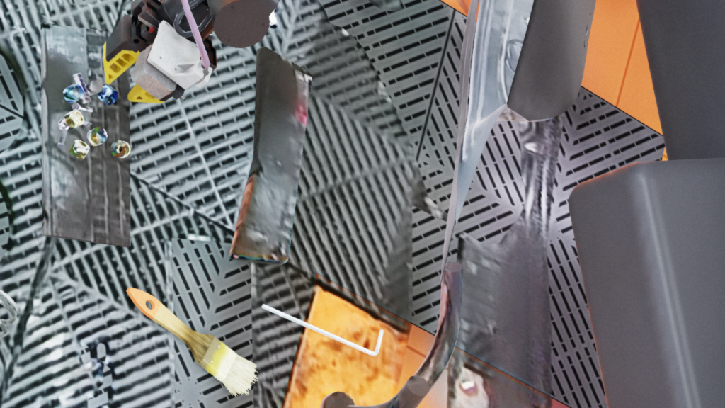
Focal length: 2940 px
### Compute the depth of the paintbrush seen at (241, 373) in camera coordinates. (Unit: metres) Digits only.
3.15

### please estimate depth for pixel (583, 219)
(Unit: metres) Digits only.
3.10

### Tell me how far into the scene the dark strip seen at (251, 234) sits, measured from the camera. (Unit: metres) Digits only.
3.21

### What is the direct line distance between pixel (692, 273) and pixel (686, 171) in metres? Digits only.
0.11

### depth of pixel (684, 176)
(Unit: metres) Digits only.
3.07

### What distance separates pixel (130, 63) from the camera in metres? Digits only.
3.03

